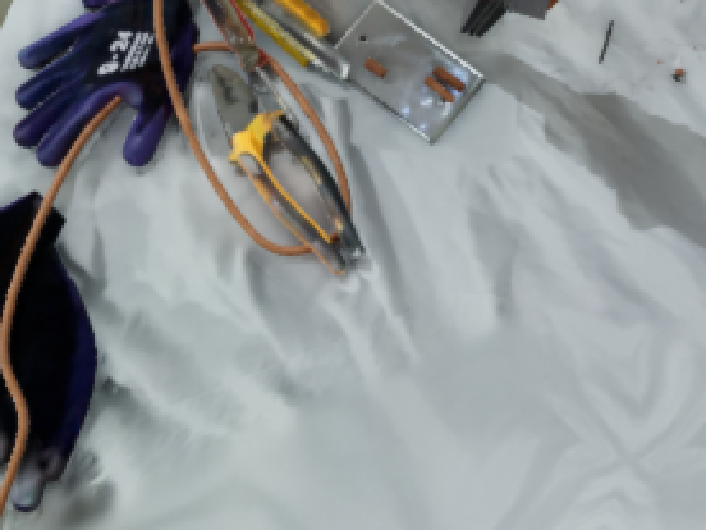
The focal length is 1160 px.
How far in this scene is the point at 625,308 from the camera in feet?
2.830

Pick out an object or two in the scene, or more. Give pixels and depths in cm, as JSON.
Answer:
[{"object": "yellow utility knife", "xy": [282, 24], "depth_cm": 93.2}, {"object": "metal plate", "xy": [423, 106], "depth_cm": 91.1}]

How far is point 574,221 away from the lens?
883 millimetres

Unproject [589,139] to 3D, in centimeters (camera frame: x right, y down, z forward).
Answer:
(18.6, -9.9, 89.7)

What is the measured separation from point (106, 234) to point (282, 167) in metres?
0.144

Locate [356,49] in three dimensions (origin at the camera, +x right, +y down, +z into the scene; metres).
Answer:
(0.004, -0.171, 0.927)

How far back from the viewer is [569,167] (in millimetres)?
893

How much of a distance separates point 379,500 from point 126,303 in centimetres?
24.4

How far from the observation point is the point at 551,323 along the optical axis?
866 mm

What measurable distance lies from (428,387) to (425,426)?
29 millimetres

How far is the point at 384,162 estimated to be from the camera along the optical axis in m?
0.909

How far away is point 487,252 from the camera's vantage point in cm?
88.4

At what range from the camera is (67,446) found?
2.865ft

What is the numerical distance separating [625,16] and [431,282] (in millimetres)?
270

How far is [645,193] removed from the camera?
882mm
